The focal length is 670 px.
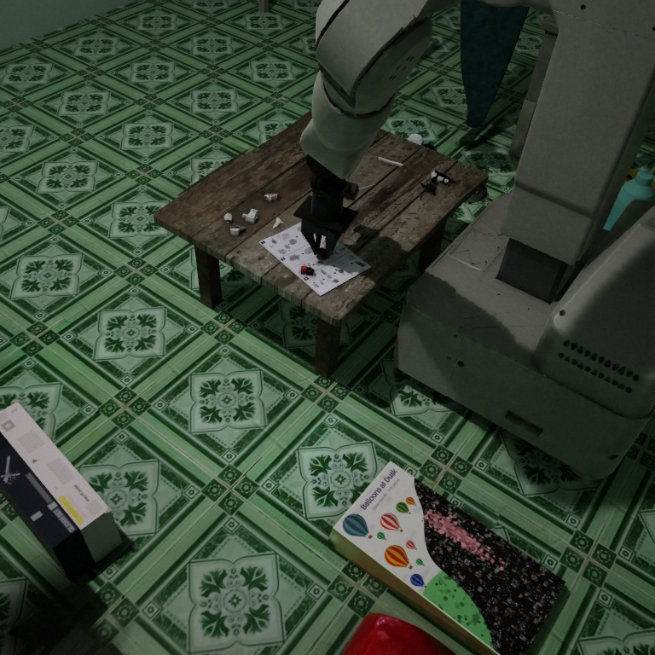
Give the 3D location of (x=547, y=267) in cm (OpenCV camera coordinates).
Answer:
(42.4, -11.6, 129.4)

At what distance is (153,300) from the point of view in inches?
64.06

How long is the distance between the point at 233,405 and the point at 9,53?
182.7cm

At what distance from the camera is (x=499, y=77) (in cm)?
206.6

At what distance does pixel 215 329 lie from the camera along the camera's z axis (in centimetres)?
157.3

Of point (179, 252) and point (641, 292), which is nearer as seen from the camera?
point (641, 292)

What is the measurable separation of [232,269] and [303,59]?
1.22 meters

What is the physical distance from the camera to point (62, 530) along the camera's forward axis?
1.08m

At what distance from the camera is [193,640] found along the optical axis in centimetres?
109.9

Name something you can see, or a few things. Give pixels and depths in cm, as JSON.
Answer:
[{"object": "balloon puzzle box", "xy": [386, 580], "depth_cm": 116.6}, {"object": "model kit box", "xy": [75, 553], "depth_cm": 111.8}]

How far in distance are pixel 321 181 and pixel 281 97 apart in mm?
1286

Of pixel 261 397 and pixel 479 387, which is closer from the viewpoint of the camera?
pixel 479 387

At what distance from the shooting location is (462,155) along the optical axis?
2.15 m

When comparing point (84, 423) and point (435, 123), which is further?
point (435, 123)

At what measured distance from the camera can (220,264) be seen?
1.73m

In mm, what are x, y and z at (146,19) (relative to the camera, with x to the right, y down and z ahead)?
(-734, -1249, 2718)

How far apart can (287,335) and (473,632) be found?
0.75m

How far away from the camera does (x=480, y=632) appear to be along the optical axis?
109.6 cm
